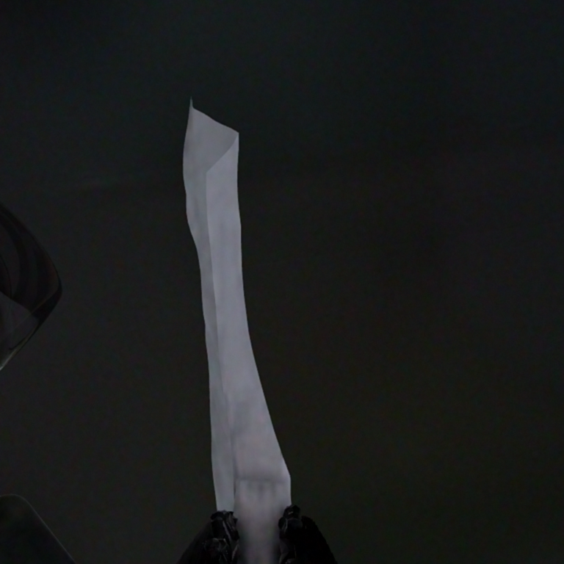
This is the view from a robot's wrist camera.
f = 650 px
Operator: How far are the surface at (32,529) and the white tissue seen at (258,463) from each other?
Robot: 18.2 centimeters
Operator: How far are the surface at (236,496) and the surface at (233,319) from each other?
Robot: 2.5 centimeters
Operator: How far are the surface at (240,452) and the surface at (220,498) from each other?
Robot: 7.3 centimeters
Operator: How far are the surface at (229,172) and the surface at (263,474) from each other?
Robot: 4.6 centimeters
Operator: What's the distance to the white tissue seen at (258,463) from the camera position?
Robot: 9.4 centimeters
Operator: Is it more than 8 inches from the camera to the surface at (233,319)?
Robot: No
